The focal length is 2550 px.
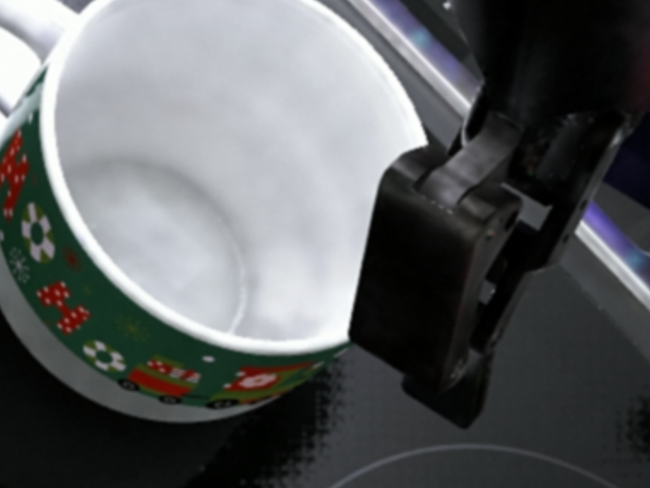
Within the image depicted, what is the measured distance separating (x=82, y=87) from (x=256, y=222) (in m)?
0.07

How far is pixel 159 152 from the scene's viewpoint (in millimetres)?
798

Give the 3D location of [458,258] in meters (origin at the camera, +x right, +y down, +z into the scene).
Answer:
(0.030, 0.003, 0.569)

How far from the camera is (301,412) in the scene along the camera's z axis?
797mm

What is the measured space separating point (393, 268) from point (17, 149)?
16.3cm

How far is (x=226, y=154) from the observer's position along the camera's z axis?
2.626 ft

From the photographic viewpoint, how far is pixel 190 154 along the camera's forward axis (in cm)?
80.0

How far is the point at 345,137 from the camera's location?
0.77m

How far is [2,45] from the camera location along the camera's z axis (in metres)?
0.80

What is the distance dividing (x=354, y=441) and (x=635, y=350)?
11.9 cm

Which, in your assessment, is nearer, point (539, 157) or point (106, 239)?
point (539, 157)

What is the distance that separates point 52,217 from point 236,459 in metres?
0.12

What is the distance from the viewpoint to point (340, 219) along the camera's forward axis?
783mm

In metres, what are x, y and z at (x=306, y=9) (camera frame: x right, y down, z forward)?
(-0.006, -0.069, 0.749)

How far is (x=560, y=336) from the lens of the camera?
2.799ft

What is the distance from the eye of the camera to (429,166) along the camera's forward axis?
572 mm

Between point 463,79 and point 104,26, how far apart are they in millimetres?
182

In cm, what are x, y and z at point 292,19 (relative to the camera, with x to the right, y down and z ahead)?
(-1.0, -6.6, 75.5)

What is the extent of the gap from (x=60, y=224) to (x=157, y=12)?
9.1 cm
